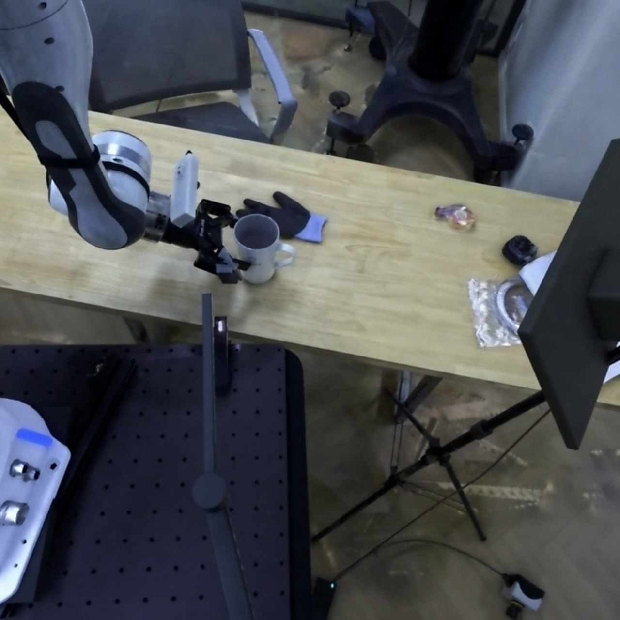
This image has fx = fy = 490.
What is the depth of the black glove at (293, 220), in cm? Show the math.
True size: about 18.3 cm
Edges: (247, 198), (321, 233)
Apparent size = sqrt((321 - 247)^2 + (233 - 198)^2) = 82 px
Distance from the camera = focal length * true size / apparent size = 490 * 18.3 / 82 = 109.4 cm
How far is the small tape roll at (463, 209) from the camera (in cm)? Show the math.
True size: about 8.1 cm
Edges: (440, 206), (472, 224)
Apparent size = sqrt((472 - 440)^2 + (224 - 206)^2) = 37 px
Distance from the camera = focal length * true size / apparent size = 490 * 8.1 / 37 = 107.3 cm
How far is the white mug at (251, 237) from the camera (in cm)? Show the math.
True size: about 12.4 cm
Edges: (239, 219), (274, 270)
Apparent size = sqrt((274 - 239)^2 + (270 - 219)^2) = 62 px
Distance from the camera = focal length * true size / apparent size = 490 * 12.4 / 62 = 98.0 cm
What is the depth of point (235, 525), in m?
0.58
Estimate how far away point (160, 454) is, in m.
0.61
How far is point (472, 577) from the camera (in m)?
1.38
